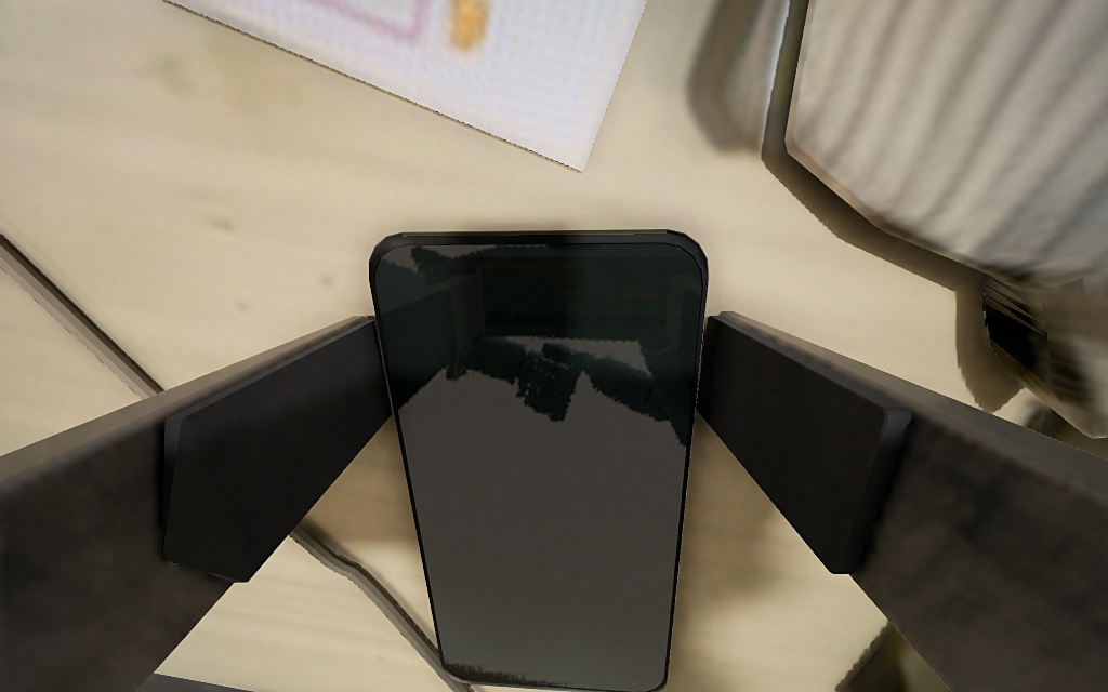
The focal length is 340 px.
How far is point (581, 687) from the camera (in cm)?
13.2
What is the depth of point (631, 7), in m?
0.071
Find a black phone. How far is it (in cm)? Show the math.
Location: (588, 400)
Opposite edges: (402, 460), (690, 460)
Apparent size = 690 - 402 = 288 px
True size: about 8.4 cm
Distance = focal length * true size / apparent size = 340 * 8.4 / 288 = 9.9 cm
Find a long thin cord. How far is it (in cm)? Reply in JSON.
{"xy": [68, 313], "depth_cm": 10.0}
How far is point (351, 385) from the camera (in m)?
0.079
